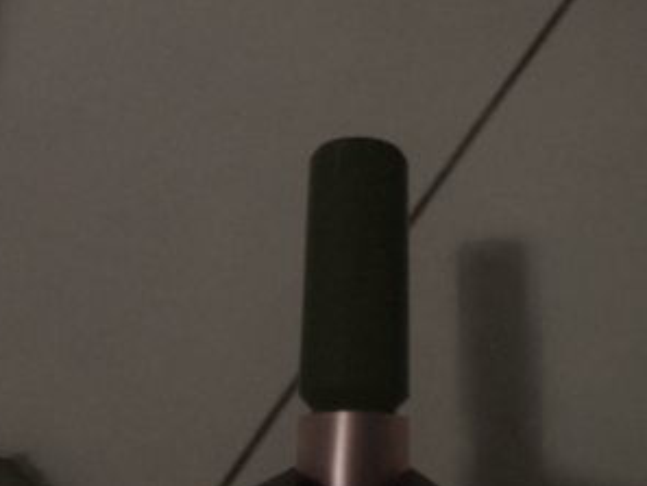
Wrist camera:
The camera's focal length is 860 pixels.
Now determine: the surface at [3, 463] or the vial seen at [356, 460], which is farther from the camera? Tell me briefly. The surface at [3, 463] is more distant.
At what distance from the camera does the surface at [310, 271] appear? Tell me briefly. Its depth is about 157mm.
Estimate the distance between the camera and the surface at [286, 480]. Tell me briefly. 139mm from the camera.
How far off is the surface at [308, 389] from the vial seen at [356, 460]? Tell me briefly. Best guess: 15mm.
